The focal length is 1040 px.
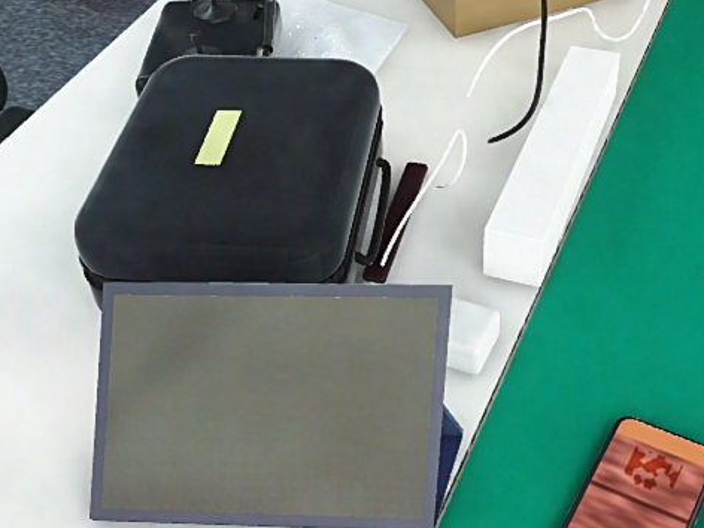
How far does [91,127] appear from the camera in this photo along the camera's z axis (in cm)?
100.7

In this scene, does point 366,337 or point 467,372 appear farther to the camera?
point 467,372

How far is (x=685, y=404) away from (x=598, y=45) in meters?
0.46

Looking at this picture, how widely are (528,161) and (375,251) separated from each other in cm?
14.8

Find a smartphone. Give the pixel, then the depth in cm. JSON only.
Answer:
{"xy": [649, 482], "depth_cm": 65.9}

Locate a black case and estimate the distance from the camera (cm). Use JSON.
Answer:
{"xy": [300, 140], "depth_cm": 81.1}

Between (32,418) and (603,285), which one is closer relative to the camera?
(32,418)

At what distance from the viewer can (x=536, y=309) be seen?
786 millimetres

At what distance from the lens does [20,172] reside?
96.3cm

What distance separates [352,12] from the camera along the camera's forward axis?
112.5cm

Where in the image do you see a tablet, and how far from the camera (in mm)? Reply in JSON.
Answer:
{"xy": [227, 406], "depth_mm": 660}

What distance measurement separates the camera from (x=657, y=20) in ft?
3.53

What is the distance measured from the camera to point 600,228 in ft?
2.78

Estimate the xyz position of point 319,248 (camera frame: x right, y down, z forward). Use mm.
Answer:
(-22, -11, 731)

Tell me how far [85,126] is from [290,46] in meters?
0.23

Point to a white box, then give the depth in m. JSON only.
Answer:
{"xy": [518, 251], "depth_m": 0.791}

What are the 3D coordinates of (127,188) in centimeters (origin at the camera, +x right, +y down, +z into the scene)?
(-16.9, -5.7, 78.3)

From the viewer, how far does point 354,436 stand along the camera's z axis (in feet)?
2.14

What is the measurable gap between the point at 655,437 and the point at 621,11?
1.854 feet

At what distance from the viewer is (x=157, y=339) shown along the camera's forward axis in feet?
2.17

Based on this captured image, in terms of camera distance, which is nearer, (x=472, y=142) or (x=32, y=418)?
(x=32, y=418)
